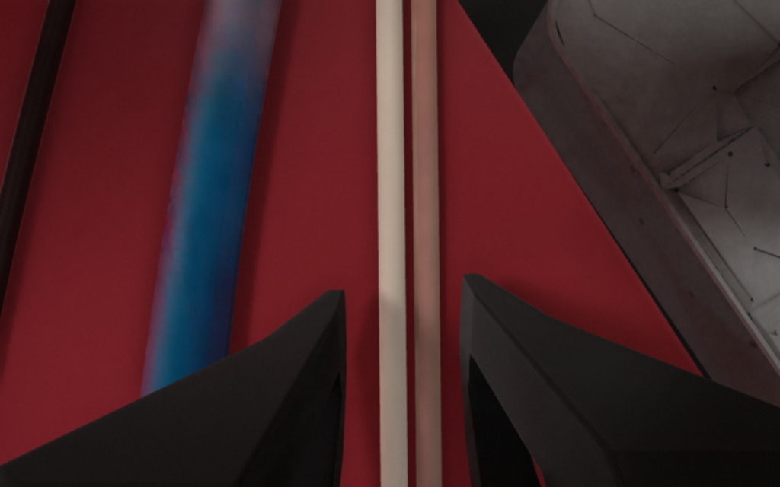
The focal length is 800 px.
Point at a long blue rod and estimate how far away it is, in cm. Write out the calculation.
Pixel: (234, 73)
Endpoints: (169, 192), (247, 204)
Span in pixels = √((247 - 169)² + (204 - 192)²) = 79 px
Physical span ≈ 1.3 cm
Distance = focal length · physical span / span in pixels = 800 · 1.3 / 79 = 13.2 cm
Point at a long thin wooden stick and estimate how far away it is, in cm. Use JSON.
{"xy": [392, 378], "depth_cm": 13.9}
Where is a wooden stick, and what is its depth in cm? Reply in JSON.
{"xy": [430, 253], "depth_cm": 14.0}
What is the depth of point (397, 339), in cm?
14.0
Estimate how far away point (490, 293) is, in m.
0.110
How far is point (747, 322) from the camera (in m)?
0.643
